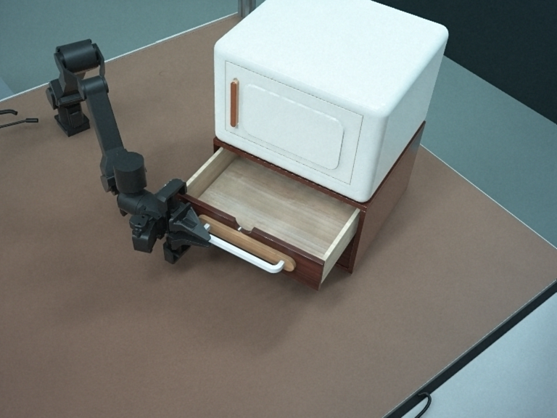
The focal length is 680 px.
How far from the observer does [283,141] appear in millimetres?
1254

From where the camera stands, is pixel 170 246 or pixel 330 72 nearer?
pixel 330 72

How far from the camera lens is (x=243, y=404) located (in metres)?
1.209

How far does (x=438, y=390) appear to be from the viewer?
126.4 centimetres

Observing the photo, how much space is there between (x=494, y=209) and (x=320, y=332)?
54.4 centimetres

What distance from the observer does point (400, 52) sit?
120.6 cm

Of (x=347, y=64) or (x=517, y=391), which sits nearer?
(x=347, y=64)

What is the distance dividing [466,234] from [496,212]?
0.109 meters

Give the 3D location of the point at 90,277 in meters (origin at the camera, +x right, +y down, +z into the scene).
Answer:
(-0.382, 0.139, 1.376)

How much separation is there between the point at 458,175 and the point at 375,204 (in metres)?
0.407

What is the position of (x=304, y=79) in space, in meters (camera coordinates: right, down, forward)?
(0.044, -0.219, 1.146)

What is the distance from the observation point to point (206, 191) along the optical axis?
1388 millimetres

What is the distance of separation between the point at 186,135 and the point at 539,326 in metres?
0.921

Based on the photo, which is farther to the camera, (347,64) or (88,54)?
(88,54)

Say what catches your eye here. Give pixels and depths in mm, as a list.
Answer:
- white box (302, 59): 1176 mm

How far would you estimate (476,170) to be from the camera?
8.955ft

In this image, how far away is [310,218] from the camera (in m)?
1.354

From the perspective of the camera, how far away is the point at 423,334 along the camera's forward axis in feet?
4.363
